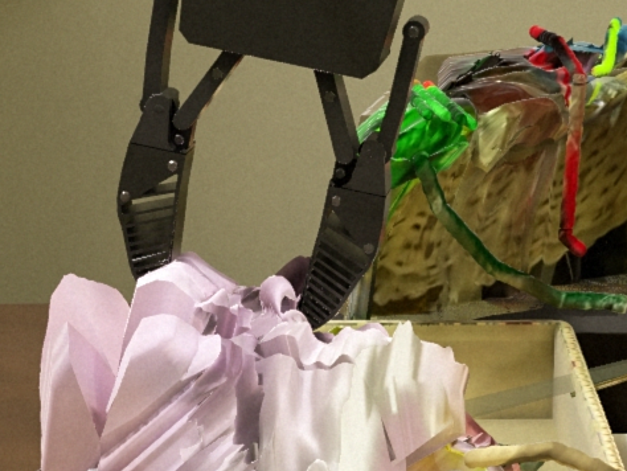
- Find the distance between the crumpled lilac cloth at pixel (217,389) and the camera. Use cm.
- About 138 cm.
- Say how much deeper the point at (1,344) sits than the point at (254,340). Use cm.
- About 96 cm.
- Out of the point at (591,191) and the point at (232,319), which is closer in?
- The point at (232,319).
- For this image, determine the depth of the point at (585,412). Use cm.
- About 197 cm.
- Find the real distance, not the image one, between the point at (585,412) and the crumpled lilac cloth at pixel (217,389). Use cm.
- About 62 cm.
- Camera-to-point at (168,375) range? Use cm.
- About 137 cm.
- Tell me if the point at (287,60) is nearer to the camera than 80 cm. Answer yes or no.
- No.
